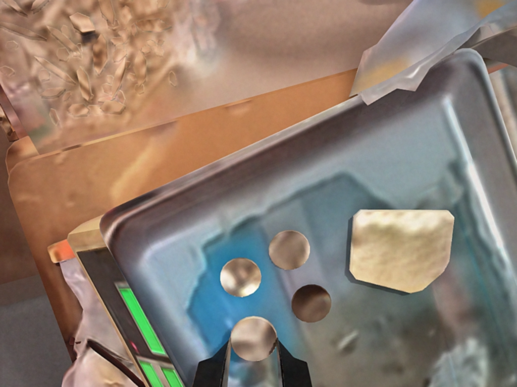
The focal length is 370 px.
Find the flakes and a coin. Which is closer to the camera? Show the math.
Flakes: pixel (139, 76), depth ~ 34.5 cm
Coin: pixel (263, 335), depth ~ 19.4 cm
Comparison: 19.4 < 34.5
Closer to the camera: coin
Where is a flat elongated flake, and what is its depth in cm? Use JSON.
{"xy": [105, 4], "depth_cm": 33.6}
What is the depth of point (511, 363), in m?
0.24
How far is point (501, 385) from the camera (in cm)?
24.6
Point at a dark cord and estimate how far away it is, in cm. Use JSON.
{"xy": [111, 360], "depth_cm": 35.5}
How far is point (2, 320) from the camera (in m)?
0.58
